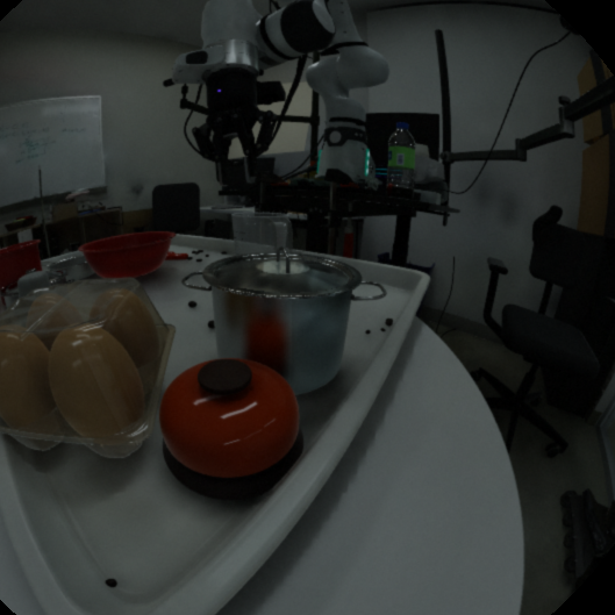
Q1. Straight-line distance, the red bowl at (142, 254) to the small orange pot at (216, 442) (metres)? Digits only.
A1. 0.331

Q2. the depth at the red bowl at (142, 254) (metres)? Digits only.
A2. 0.329

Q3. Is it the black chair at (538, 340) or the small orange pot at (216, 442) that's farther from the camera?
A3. black chair

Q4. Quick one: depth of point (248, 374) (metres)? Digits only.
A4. 0.111

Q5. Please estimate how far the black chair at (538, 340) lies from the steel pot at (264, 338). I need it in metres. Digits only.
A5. 1.040

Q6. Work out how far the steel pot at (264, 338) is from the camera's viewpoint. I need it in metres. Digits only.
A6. 0.144

